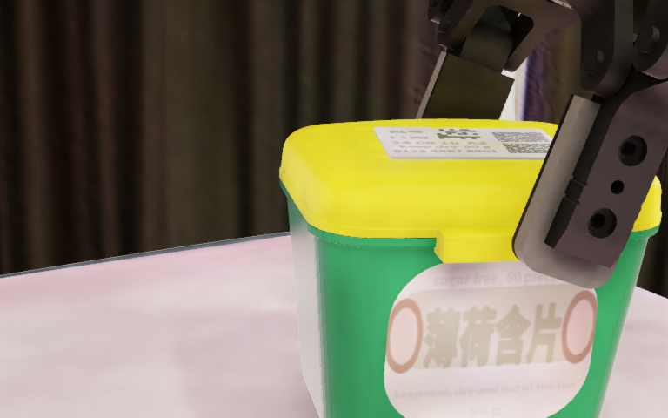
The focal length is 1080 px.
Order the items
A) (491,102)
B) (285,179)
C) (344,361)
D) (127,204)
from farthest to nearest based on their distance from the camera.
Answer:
(127,204) → (491,102) → (285,179) → (344,361)

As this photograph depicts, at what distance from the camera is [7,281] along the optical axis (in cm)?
36.0

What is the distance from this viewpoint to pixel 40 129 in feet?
2.007

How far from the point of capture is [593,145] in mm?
222

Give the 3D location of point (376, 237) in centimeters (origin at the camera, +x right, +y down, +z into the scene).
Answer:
(0.9, 0.6, 24.2)

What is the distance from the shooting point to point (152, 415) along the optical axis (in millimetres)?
292

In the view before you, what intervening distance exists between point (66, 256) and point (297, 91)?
0.166 metres

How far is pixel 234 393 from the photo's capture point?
1.005ft

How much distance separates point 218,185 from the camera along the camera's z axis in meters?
0.637

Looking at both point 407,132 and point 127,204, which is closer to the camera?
point 407,132

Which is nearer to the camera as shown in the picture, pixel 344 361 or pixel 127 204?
pixel 344 361

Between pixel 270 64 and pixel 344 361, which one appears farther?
pixel 270 64

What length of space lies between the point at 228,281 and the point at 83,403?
9.1 centimetres

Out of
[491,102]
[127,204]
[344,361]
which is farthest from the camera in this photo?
[127,204]

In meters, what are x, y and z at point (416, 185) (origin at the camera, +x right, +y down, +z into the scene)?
(0.018, -0.005, 0.243)

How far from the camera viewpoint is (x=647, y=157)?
222 mm

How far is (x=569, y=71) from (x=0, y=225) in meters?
0.377

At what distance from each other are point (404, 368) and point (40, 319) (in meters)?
0.133

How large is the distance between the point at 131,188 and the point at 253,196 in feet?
0.233

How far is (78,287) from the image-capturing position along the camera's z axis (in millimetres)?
359

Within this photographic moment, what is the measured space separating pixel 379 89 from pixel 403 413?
39.4 centimetres

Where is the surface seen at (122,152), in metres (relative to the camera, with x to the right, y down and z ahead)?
(-0.122, -0.032, 0.622)

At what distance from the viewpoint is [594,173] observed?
0.723ft
